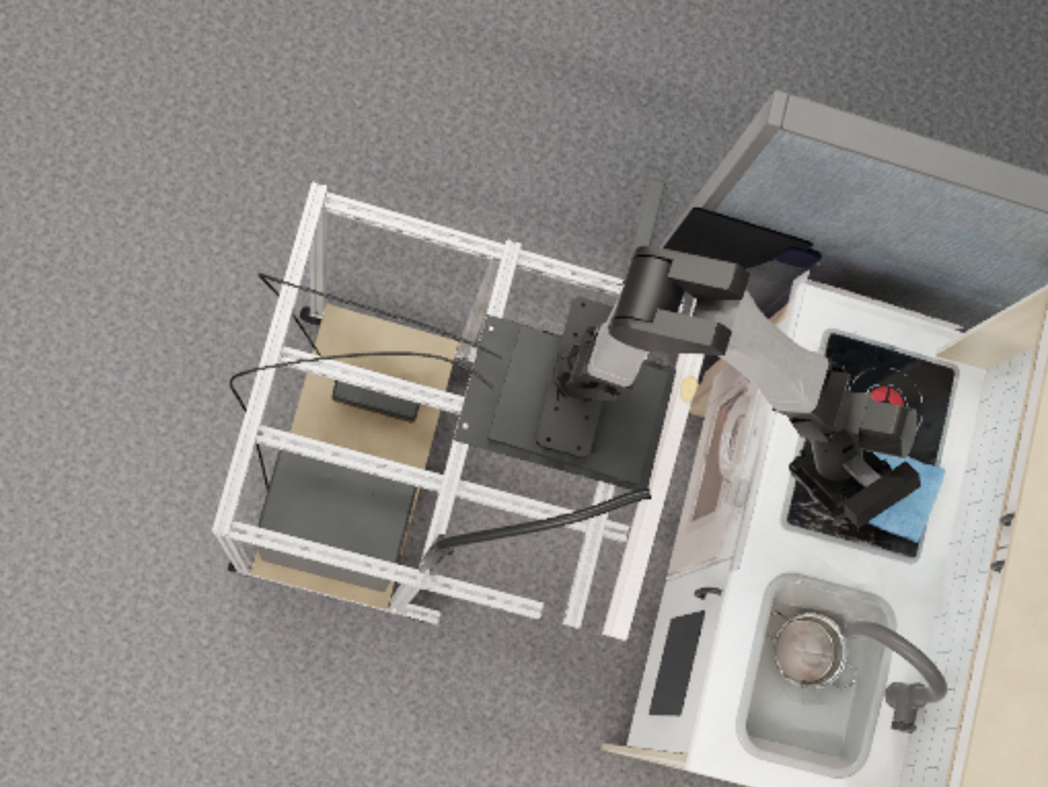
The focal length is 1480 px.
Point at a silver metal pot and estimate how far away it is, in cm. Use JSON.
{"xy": [802, 648], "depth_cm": 197.8}
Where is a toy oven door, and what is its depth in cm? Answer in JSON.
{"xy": [703, 533], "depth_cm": 215.7}
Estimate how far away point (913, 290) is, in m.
2.12
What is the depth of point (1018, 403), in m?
1.86
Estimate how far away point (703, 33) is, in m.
2.68
